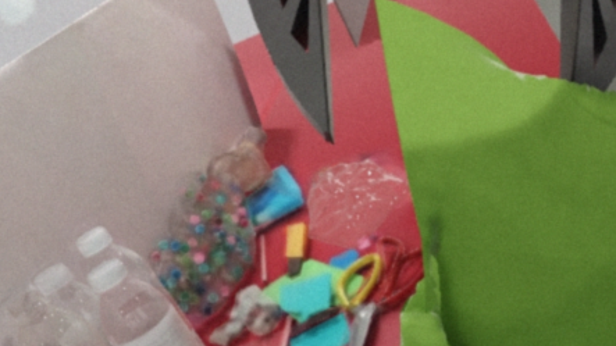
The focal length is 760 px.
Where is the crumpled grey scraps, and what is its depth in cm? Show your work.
Pixel: (245, 296)
Opposite edges: (210, 342), (260, 290)
Size in the image = sqrt((260 - 210)**2 + (342 - 290)**2) = 72 px
Physical size ~ 9.3 cm
Distance = focal length * physical size / size in the image = 760 * 9.3 / 72 = 98.2 cm
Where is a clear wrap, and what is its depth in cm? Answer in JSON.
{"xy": [353, 188], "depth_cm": 112.8}
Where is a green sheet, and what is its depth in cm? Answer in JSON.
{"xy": [508, 238], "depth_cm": 14.1}
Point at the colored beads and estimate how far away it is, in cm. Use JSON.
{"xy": [216, 235], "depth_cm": 110.4}
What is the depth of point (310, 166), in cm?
133.9
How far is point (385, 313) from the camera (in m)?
0.845
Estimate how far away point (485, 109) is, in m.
0.154
